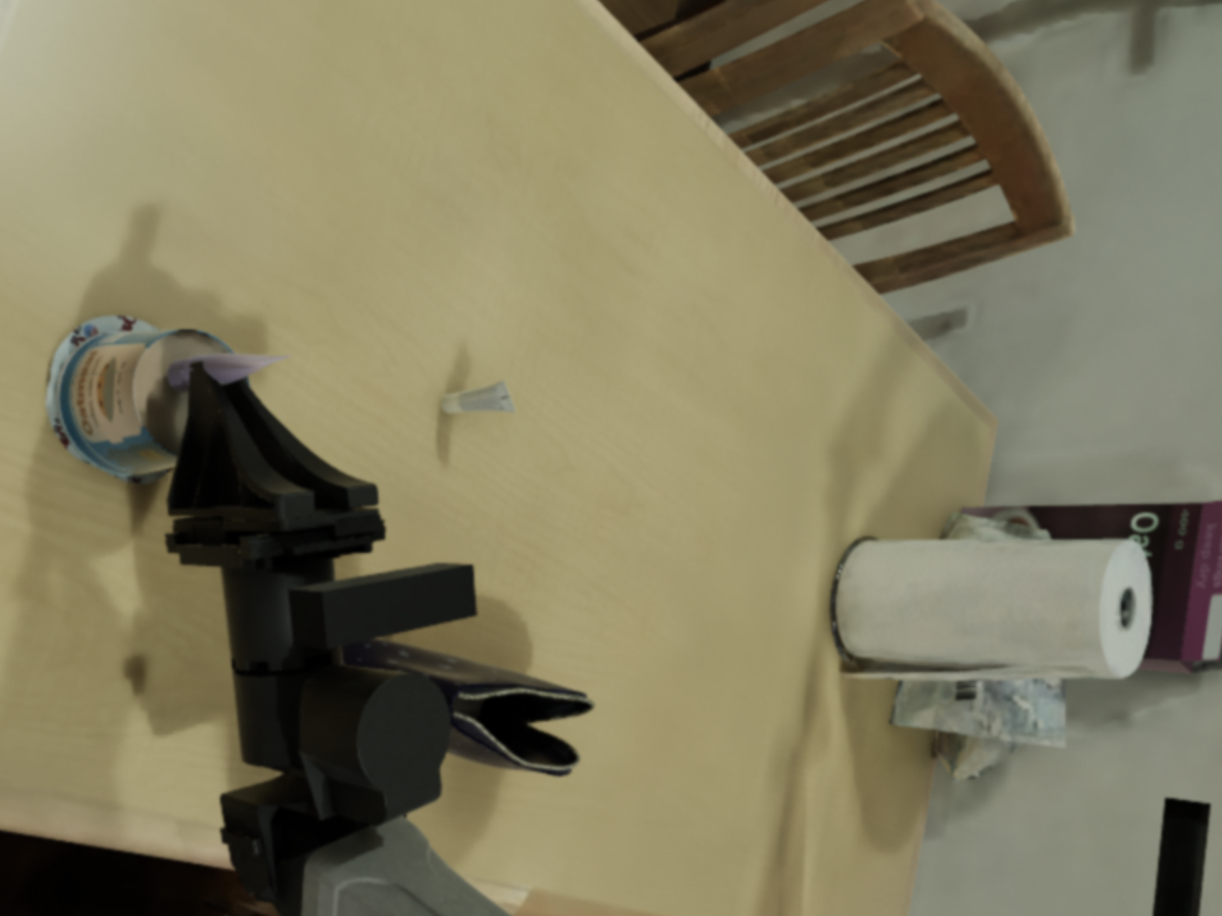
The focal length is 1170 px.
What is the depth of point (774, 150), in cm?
144.1
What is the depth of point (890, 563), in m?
1.261
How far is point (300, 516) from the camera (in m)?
0.549
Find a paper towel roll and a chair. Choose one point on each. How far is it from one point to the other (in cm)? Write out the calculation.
Paper towel roll: at (997, 600), depth ≈ 116.5 cm
Chair: at (900, 22), depth ≈ 118.1 cm
Offset in the image plane ≈ 58.9 cm
Depth offset = 118.1 - 116.5 = 1.6 cm
Distance = √(offset in the image plane² + depth offset²) = √(58.9² + 1.6²) = 58.9 cm
